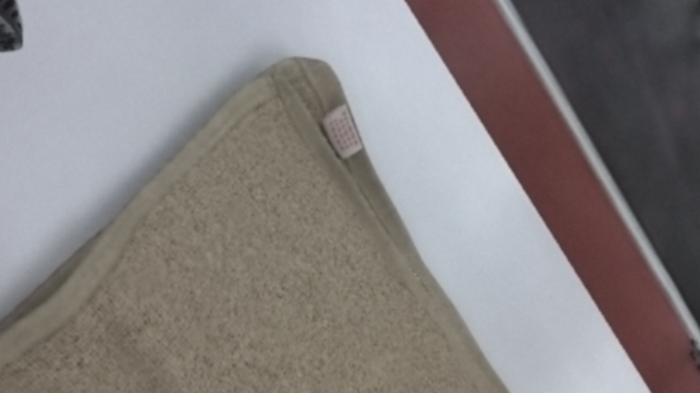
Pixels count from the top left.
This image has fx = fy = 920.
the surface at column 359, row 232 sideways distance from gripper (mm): 38 right
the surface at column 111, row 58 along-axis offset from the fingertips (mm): 206
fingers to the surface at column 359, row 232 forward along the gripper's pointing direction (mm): 314
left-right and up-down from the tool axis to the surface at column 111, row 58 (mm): 62 left, 71 up
